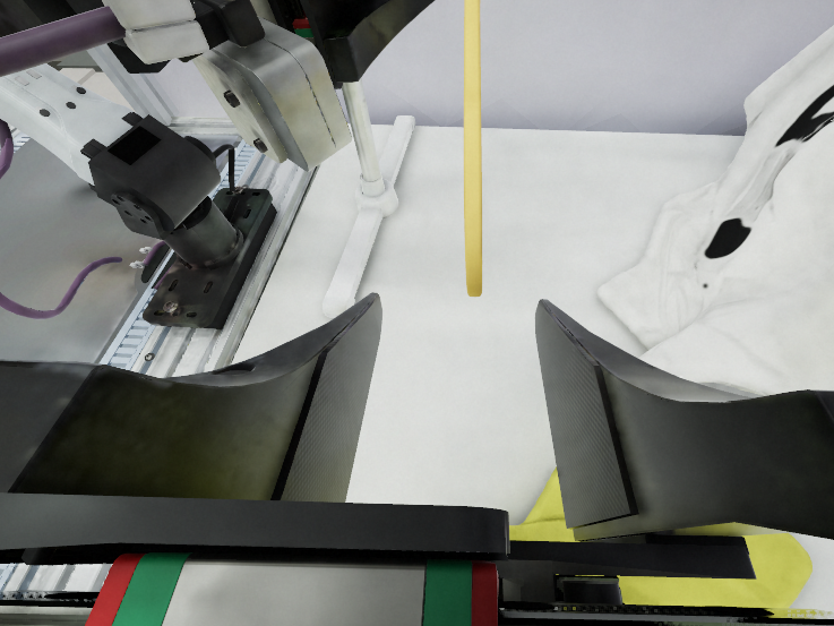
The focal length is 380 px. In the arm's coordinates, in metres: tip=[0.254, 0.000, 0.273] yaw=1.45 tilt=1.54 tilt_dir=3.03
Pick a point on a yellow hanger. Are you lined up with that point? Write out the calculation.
Yellow hanger: at (473, 97)
Where the gripper would land if it went straight down: (470, 437)
Gap right in the picture ≈ 0.005 m
Gap up in the picture ≈ 0.046 m
Picture right, in the arm's axes = (cos(yaw), sin(yaw)) = (cos(1.45), sin(1.45)) = (0.121, 0.993)
Picture up, in the arm's axes = (-sin(yaw), cos(yaw)) = (-0.993, 0.121)
Move = gap right × picture right + gap up × picture up = 0.005 × (0.121, 0.993) + 0.046 × (-0.993, 0.121) = (-0.045, 0.011) m
Target = tip + move = (0.254, 0.000) + (-0.045, 0.011) = (0.209, 0.011) m
Distance to move = √((-0.045)² + 0.011²) = 0.046 m
Lined up (within 0.02 m)? 0.046 ≥ 0.02, so no
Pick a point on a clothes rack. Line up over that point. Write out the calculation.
Clothes rack: at (344, 289)
Where the gripper would land if it went straight down: (470, 437)
Gap right in the picture ≈ -0.143 m
Gap up in the picture ≈ 0.152 m
Picture right, in the arm's axes = (cos(yaw), sin(yaw)) = (cos(1.45), sin(1.45)) = (0.121, 0.993)
Picture up, in the arm's axes = (-sin(yaw), cos(yaw)) = (-0.993, 0.121)
Move = gap right × picture right + gap up × picture up = -0.143 × (0.121, 0.993) + 0.152 × (-0.993, 0.121) = (-0.168, -0.124) m
Target = tip + move = (0.254, 0.000) + (-0.168, -0.124) = (0.086, -0.124) m
Distance to move = √((-0.168)² + (-0.124)²) = 0.209 m
Lined up to begin with (within 0.02 m)? 0.209 ≥ 0.02, so no
